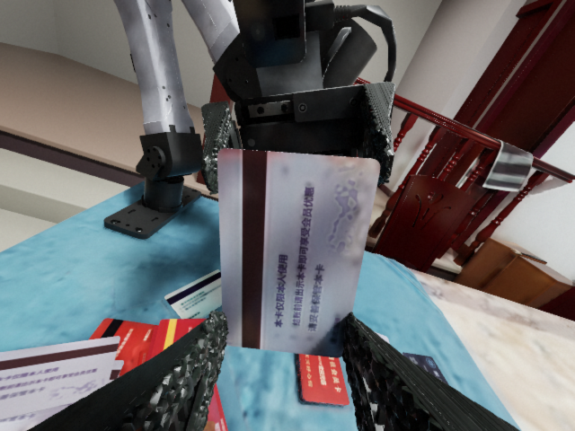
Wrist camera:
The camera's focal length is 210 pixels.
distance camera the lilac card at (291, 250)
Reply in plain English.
That's 8.0 cm.
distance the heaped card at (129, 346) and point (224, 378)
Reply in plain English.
About 10.0 cm, straight-line.
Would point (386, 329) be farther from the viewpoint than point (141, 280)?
Yes.
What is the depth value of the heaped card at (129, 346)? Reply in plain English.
21.3 cm from the camera.
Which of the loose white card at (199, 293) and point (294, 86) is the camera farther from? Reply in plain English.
The loose white card at (199, 293) is farther.
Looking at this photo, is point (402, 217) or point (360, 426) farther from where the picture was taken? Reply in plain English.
That's point (402, 217).
